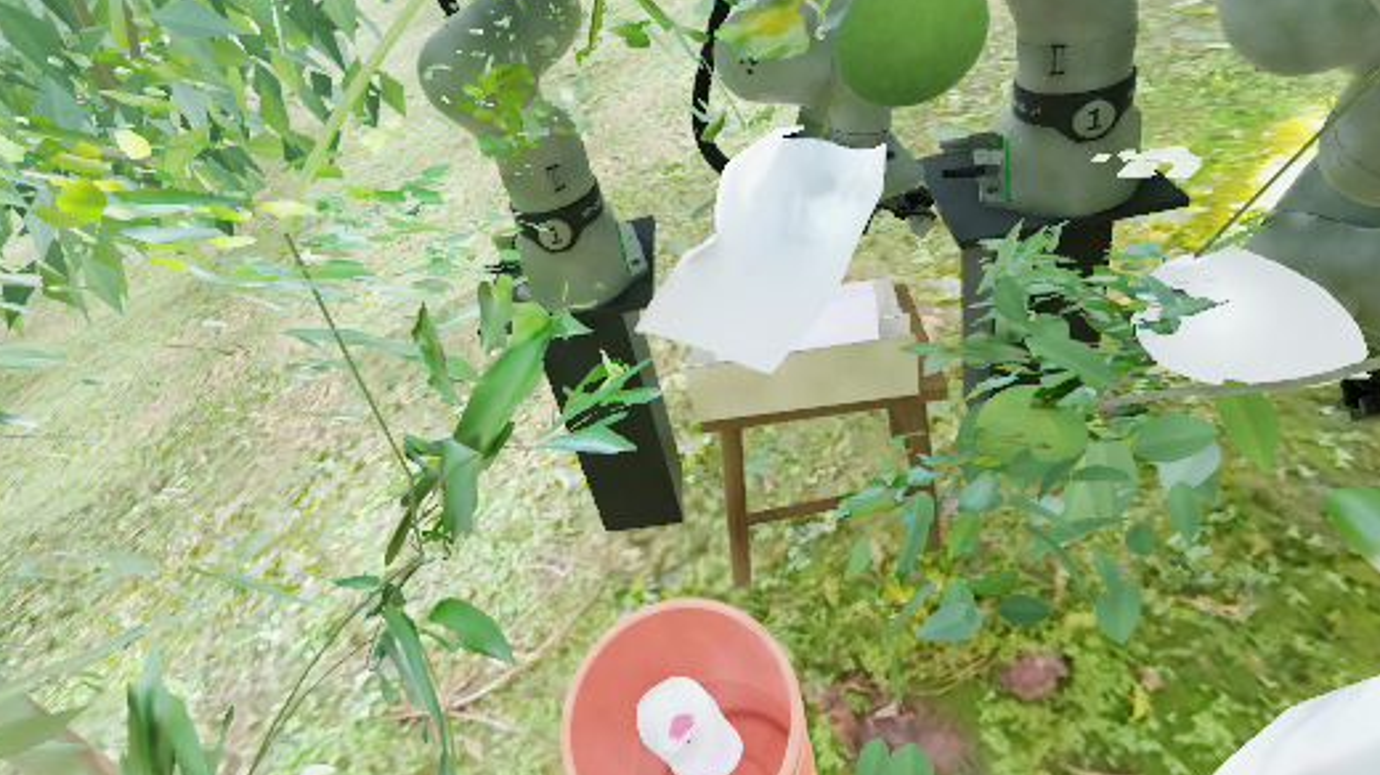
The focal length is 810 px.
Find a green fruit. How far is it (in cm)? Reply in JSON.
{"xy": [940, 38], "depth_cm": 37.4}
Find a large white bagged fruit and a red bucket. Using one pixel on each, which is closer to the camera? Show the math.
Large white bagged fruit: pixel (784, 245), depth: about 41.9 cm
Red bucket: pixel (699, 640), depth: about 103.7 cm
Depths: 41.9 < 103.7
Closer to the camera: large white bagged fruit
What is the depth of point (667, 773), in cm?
111.4
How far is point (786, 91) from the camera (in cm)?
75.2
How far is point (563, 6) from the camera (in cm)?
93.8
